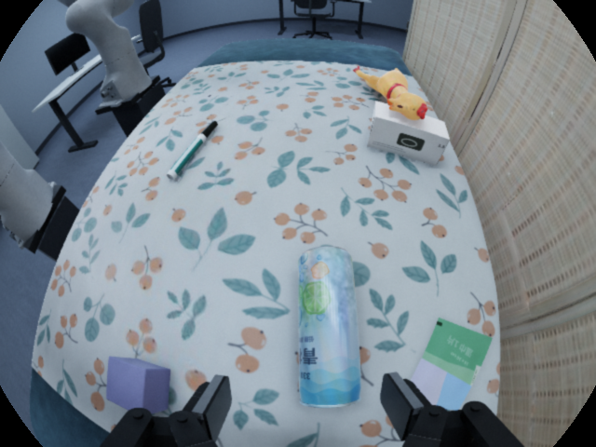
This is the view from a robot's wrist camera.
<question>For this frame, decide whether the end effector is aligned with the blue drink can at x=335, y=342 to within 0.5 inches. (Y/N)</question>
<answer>N</answer>
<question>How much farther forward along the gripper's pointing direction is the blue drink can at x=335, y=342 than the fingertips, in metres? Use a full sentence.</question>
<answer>For the fingertips to be even with the blue drink can at x=335, y=342, the arm must advance 0.061 metres.</answer>
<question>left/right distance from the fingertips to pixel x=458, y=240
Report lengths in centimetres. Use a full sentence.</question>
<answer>Lining my fingers up with pixel x=458, y=240 takes a sideways move of 22.2 centimetres to the right.</answer>
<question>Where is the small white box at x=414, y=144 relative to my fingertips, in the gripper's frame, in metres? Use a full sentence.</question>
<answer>The fingertips will meet the small white box at x=414, y=144 after a gripper-frame move of 0.185 metres to the right, 0.237 metres up and 0.204 metres forward.</answer>
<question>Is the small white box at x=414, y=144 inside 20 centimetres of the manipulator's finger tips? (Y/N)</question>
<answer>N</answer>
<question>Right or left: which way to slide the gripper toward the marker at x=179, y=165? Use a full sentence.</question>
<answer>The marker at x=179, y=165 lies to the gripper's left.</answer>
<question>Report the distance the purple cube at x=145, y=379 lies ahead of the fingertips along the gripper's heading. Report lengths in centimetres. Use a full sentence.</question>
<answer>Moving straight along its axis, the tool tip reaches the level of the purple cube at x=145, y=379 after 4.6 centimetres.</answer>
